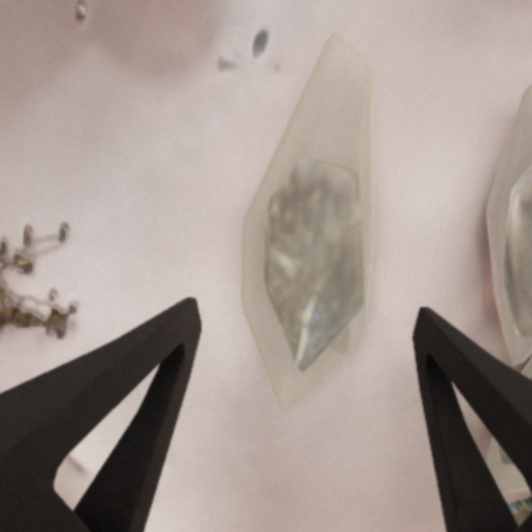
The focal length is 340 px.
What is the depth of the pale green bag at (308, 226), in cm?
15.7
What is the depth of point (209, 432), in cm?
18.5
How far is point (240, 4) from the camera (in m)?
0.17
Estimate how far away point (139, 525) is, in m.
0.08
